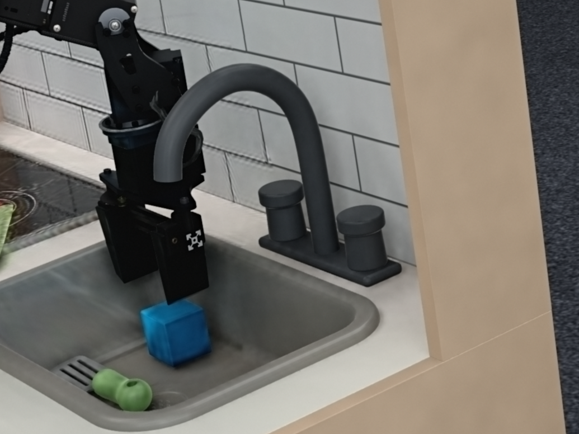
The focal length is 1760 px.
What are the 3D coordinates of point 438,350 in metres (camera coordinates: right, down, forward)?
(0.077, 0.069, 0.902)

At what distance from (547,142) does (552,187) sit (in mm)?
200

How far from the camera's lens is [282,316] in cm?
104.2

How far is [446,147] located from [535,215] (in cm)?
7.6

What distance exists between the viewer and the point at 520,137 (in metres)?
0.902

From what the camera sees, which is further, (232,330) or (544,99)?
(544,99)

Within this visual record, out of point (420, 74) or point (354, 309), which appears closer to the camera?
point (420, 74)

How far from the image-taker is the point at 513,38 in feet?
2.905

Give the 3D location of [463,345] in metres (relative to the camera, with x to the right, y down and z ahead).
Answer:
(0.090, 0.067, 0.908)

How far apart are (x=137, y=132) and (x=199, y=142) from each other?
0.121 feet

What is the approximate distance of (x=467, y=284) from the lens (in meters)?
0.902

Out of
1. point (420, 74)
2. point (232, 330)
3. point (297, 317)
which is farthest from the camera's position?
point (232, 330)

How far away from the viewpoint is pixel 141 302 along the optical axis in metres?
1.132

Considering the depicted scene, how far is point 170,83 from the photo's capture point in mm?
1021

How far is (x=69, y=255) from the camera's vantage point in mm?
1115

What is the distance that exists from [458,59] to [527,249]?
4.59 inches

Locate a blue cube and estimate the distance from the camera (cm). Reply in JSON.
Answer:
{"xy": [168, 335], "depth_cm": 107.4}

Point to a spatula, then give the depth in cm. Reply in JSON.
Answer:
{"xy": [108, 388], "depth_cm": 104.3}

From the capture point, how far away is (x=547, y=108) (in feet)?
9.651
